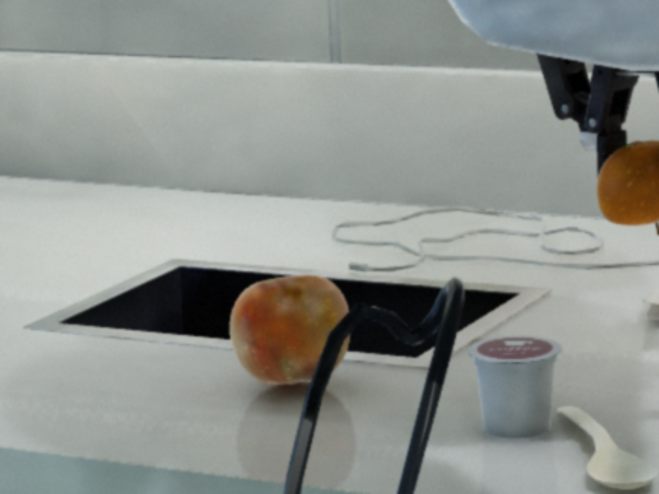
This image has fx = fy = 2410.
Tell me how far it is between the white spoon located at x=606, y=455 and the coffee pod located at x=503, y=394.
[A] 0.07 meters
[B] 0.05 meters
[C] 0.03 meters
[A]
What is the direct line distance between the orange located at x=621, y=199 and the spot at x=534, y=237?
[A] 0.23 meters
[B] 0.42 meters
[B]
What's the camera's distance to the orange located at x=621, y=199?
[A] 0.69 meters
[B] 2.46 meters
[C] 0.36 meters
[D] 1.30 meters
[D]
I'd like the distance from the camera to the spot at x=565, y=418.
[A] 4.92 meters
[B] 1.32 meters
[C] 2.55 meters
[B]
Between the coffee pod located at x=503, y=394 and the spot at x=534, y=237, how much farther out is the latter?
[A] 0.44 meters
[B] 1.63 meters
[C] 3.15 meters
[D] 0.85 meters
[A]
